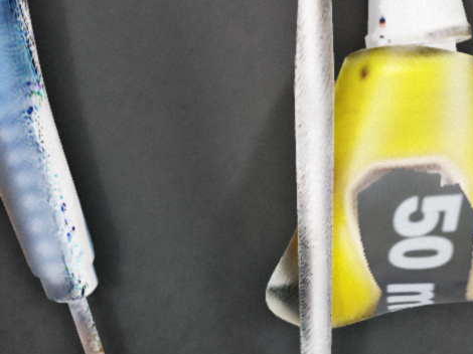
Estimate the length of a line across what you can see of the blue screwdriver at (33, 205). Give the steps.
Actual size ≈ 1.1 cm
Edges: (7, 212), (76, 194)
Apparent size = sqrt((76 - 7)^2 + (212 - 194)^2) = 71 px
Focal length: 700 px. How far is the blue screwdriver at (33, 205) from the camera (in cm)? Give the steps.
Distance = focal length * actual size / apparent size = 700 * 1.1 / 71 = 10.8 cm
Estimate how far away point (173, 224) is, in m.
0.121
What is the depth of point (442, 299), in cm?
11.1
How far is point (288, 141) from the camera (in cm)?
11.6
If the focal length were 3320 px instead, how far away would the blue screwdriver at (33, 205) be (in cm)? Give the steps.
Distance = focal length * actual size / apparent size = 3320 * 1.1 / 71 = 51.4 cm
